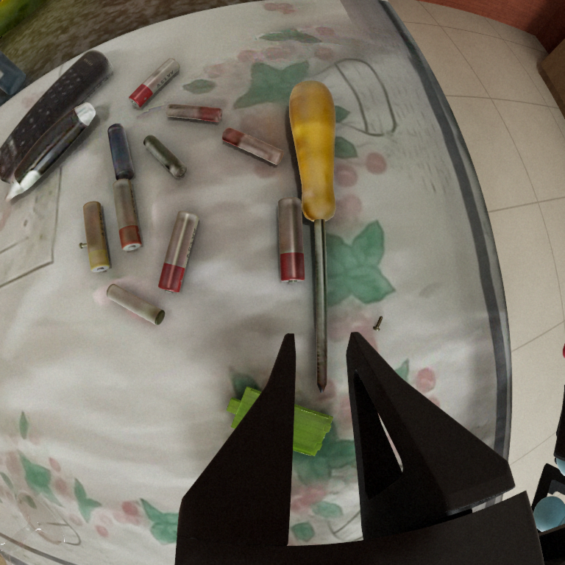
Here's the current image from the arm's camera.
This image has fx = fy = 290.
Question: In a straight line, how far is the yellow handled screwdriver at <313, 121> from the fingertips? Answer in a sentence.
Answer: From the fingertips, the distance to the yellow handled screwdriver at <313, 121> comes to 127 millimeters.

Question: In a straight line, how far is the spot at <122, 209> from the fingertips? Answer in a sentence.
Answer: From the fingertips, the distance to the spot at <122, 209> comes to 149 millimeters.

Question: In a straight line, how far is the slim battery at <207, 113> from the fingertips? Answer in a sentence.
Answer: From the fingertips, the distance to the slim battery at <207, 113> comes to 169 millimeters.

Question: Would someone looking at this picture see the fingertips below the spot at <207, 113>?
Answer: Yes.

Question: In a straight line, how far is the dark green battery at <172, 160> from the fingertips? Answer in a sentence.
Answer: From the fingertips, the distance to the dark green battery at <172, 160> comes to 150 millimeters.

